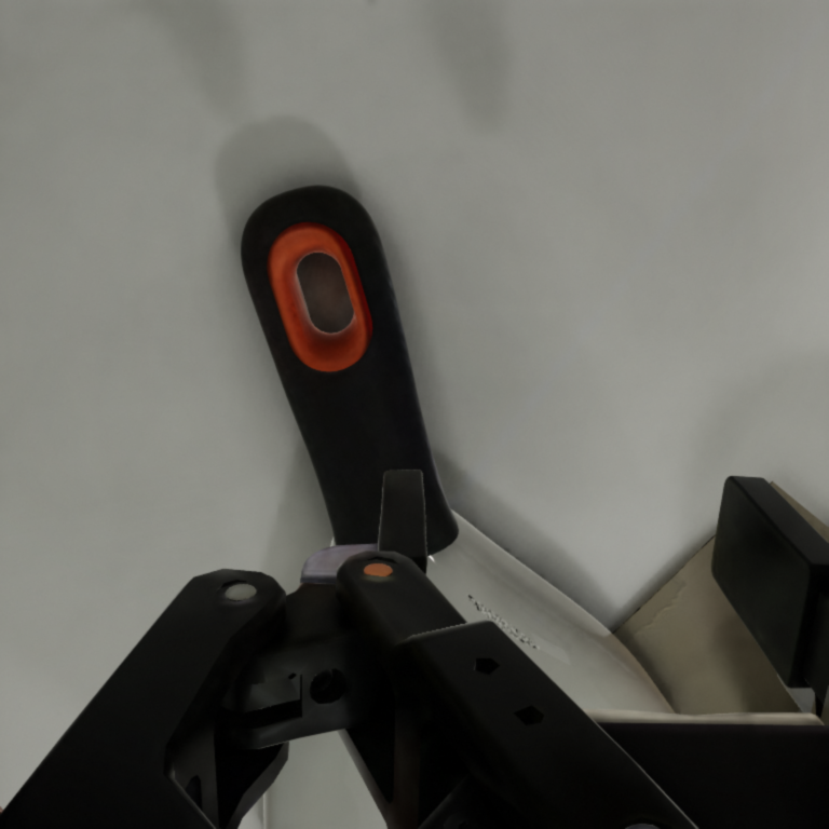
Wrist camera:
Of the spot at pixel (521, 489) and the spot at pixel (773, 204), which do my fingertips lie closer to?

spot at pixel (521, 489)

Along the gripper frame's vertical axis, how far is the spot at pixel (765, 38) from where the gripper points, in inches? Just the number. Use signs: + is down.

-3.7

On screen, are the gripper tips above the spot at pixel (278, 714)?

yes

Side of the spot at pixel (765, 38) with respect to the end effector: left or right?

right

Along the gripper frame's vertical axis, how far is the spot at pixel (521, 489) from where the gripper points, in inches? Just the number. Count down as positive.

1.4

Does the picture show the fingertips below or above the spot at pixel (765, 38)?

below

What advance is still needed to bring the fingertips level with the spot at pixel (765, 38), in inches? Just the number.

3.6

